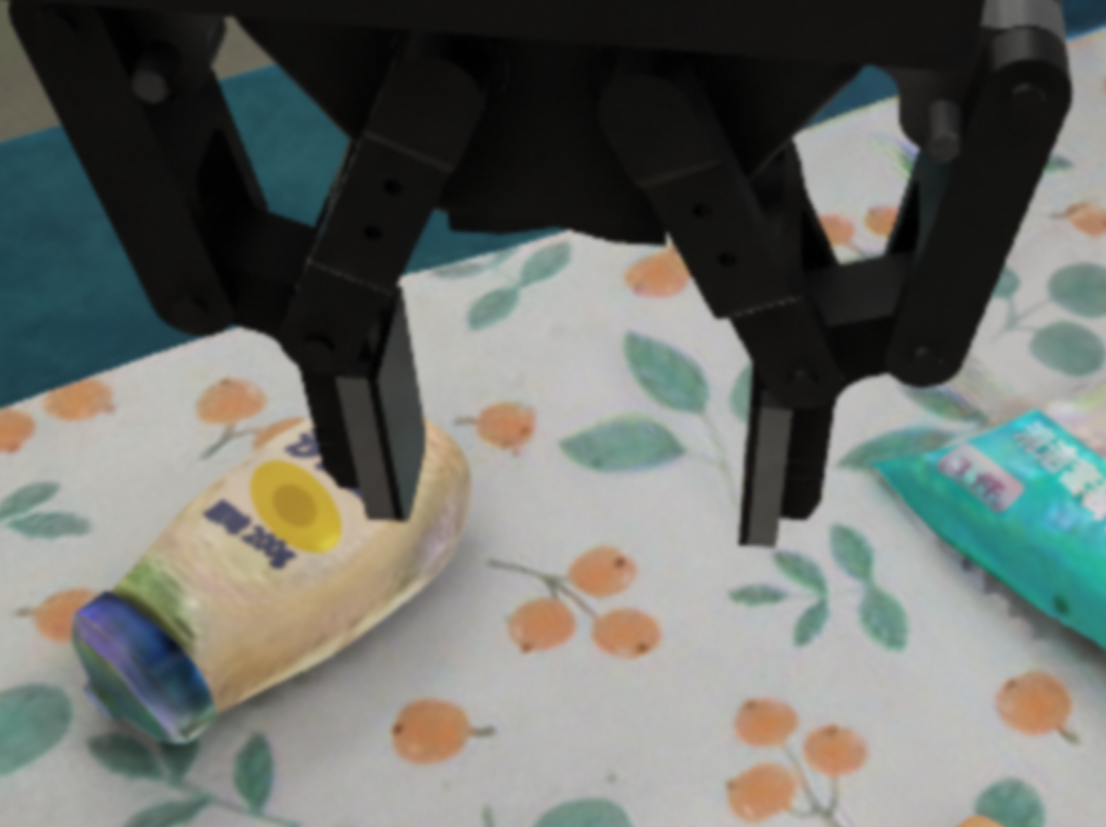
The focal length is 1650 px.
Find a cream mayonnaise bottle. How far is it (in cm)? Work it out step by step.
Pixel: (219, 564)
Edge pixels: (243, 462), (368, 628)
Apparent span = sqrt((368 - 243)**2 + (628 - 462)**2) = 208 px
True span ~ 6.9 cm
Depth = focal length * true span / apparent span = 1650 * 6.9 / 208 = 54.7 cm
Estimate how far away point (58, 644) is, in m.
0.534
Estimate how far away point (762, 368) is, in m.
0.253
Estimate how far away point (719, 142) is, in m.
0.217
